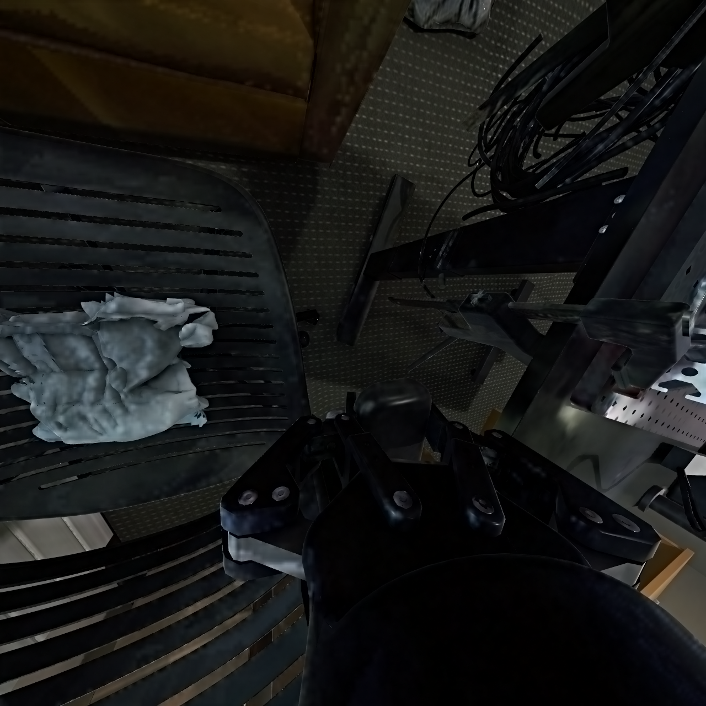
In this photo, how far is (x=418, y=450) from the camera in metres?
0.148

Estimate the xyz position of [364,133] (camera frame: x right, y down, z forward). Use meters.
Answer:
(0.039, -0.722, 0.683)

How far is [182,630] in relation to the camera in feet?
0.648

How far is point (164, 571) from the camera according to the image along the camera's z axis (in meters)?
0.241

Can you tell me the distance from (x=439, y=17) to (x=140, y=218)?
1071 mm

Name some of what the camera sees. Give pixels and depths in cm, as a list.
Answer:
- crumpled pale grey cloth (78, 360): 24.0 cm
- black chair (196, 185): 25.2 cm

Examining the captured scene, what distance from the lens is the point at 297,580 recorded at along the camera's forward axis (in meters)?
0.197

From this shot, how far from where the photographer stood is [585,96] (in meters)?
0.205

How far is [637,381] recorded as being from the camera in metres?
0.147

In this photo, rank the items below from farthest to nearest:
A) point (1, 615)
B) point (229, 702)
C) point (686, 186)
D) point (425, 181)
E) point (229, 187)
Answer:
1. point (425, 181)
2. point (1, 615)
3. point (229, 187)
4. point (229, 702)
5. point (686, 186)

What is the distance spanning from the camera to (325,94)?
14.69 inches

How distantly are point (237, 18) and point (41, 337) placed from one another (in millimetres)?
452

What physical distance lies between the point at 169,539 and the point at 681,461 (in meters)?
0.719

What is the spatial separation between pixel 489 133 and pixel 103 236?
1.249m

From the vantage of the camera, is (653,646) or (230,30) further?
(230,30)

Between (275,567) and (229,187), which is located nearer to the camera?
(275,567)

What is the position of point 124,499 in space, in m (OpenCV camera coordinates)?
(-0.370, 0.238, 0.336)

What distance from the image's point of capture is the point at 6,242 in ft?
0.727
